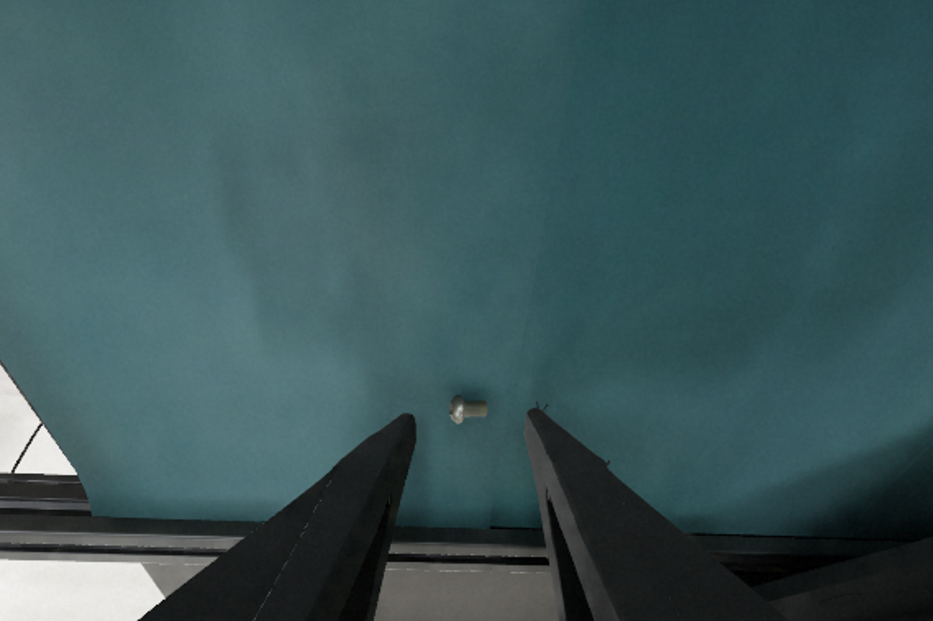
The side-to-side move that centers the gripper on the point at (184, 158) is 2.3 inches to the left.
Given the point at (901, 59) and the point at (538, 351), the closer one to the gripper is the point at (538, 351).
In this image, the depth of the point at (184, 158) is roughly 4.0 inches.
